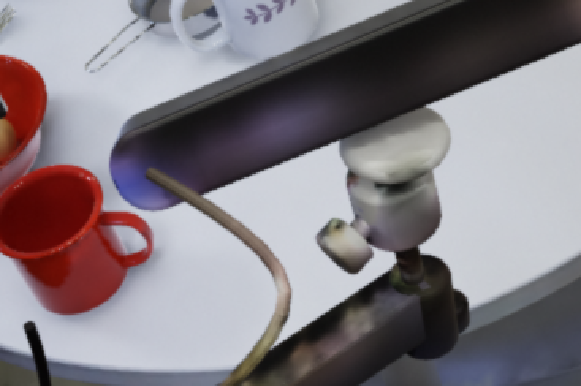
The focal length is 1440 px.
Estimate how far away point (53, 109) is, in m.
1.266
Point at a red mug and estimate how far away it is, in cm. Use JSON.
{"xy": [41, 214], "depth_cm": 111.5}
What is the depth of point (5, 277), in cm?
114.5
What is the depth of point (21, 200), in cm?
109.7
